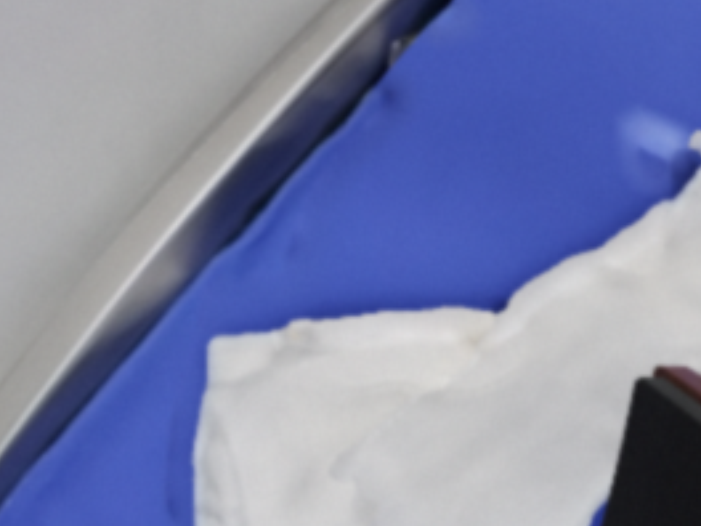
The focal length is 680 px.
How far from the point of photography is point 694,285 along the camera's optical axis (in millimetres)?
261

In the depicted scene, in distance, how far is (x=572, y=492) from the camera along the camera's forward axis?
0.744 ft

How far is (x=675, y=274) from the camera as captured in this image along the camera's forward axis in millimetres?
264

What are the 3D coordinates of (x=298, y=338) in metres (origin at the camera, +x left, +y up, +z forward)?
(0.018, -0.026, 0.233)

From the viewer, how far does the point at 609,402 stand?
23.8 cm

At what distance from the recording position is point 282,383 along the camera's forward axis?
22.6 cm

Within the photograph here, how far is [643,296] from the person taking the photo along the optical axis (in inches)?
10.24

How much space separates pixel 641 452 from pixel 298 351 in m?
0.17

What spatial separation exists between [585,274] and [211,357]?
0.15 m

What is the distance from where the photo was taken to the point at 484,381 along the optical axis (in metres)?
0.23

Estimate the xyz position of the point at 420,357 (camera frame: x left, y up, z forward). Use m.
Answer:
(-0.024, -0.032, 0.230)

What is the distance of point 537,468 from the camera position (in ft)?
0.77

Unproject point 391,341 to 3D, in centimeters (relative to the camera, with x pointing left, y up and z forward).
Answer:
(-1.4, -2.6, 22.8)

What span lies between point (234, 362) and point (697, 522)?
0.20 m

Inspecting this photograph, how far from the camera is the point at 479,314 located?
246mm
